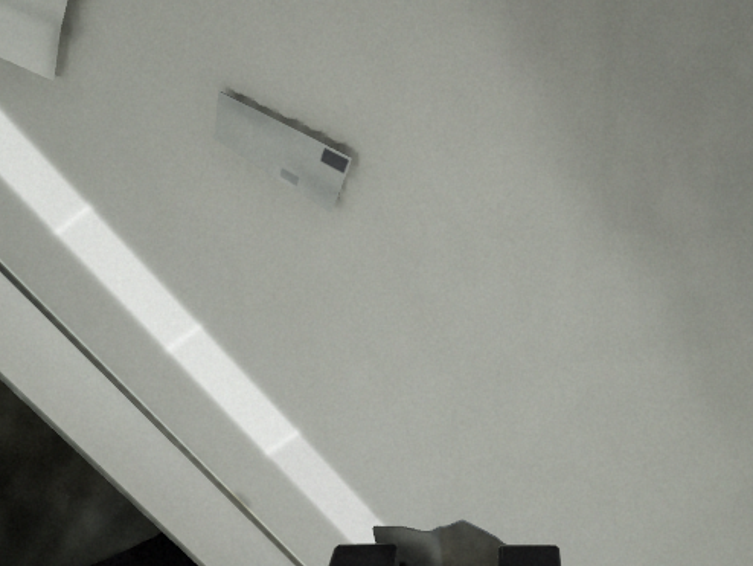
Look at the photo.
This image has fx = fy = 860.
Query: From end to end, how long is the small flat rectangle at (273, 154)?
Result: My estimate is 24 millimetres.
